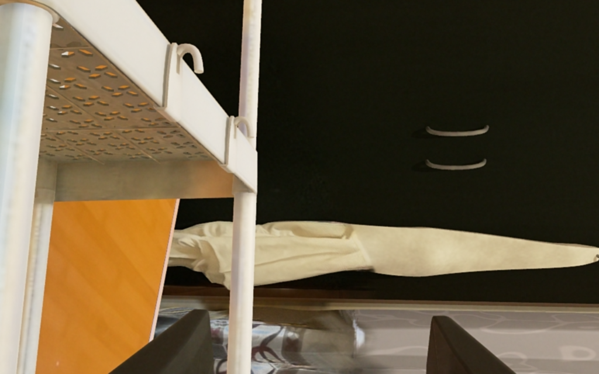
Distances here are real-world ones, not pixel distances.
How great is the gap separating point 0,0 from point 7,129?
0.04 metres

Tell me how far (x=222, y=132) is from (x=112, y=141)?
0.11m

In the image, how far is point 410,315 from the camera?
185.8 centimetres

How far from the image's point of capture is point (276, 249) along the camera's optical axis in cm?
166.7

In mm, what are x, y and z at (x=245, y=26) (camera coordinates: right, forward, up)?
(-44, 501, 129)

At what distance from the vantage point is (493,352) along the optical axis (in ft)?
5.63

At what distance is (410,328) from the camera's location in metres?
1.76

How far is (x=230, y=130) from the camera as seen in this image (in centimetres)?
38.9

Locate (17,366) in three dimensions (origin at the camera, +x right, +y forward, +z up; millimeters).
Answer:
(-213, 469, -136)

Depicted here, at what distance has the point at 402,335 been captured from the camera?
5.763 ft

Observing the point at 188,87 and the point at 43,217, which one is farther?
the point at 43,217

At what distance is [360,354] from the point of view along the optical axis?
175.9cm

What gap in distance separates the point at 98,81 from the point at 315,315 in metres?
1.64

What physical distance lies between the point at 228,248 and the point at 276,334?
0.33m

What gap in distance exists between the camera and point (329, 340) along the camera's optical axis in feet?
5.84

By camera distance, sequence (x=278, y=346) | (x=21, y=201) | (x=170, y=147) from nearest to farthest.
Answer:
1. (x=21, y=201)
2. (x=170, y=147)
3. (x=278, y=346)

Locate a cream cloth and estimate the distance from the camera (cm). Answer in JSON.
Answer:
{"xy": [302, 254], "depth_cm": 166.8}

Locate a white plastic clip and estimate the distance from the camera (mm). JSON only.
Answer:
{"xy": [230, 160], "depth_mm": 387}

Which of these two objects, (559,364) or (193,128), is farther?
(559,364)
